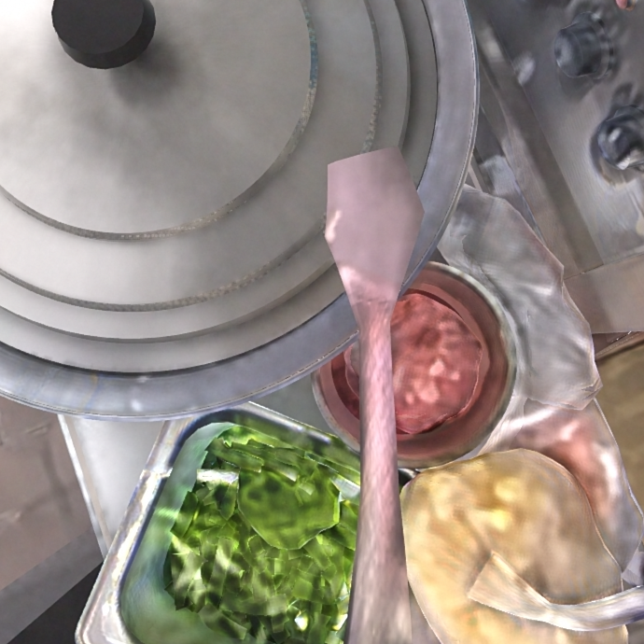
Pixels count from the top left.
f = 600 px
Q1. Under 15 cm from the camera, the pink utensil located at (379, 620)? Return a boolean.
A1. true

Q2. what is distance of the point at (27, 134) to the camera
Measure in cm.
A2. 25.0 cm

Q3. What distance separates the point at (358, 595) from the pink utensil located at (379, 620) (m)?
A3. 0.005 m

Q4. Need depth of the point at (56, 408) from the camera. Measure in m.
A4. 0.266 m

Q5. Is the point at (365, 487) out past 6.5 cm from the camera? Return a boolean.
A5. true

